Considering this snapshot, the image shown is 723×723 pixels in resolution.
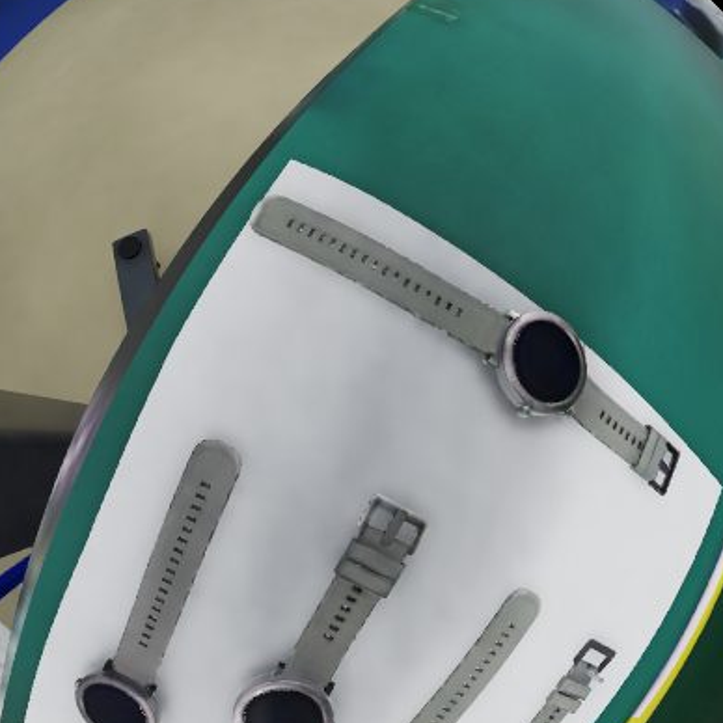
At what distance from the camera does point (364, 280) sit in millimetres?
181

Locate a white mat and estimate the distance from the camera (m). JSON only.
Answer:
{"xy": [416, 436], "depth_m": 0.173}

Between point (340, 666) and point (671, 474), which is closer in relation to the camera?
point (340, 666)

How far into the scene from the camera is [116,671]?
0.128 m

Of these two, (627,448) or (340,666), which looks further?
(627,448)

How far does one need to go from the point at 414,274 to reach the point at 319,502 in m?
0.107

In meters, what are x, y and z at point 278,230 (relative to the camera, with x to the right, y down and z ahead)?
(-0.036, -0.061, 0.181)

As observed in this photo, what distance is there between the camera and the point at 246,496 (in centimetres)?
16.0

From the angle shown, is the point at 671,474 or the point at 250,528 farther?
the point at 671,474

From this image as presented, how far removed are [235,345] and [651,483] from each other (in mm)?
223

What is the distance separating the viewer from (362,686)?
14.8 centimetres

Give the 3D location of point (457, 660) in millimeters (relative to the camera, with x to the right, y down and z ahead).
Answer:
(50, 137, 155)

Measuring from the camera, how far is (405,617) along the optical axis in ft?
0.515

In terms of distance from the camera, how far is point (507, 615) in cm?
16.0

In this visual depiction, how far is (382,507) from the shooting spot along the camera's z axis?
0.535 ft

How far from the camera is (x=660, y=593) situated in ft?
0.572

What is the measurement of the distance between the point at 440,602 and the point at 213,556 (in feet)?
0.341

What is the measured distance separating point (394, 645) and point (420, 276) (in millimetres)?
166
